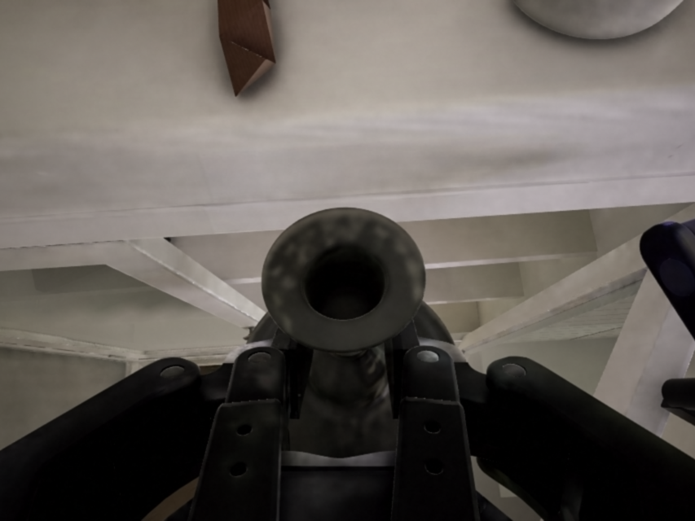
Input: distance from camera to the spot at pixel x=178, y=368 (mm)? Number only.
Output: 101
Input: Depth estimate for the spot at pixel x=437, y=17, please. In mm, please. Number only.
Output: 212
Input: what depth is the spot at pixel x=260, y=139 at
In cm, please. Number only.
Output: 20.8
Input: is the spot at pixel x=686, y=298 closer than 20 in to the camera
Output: Yes
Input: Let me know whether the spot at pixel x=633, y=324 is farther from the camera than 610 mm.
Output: No
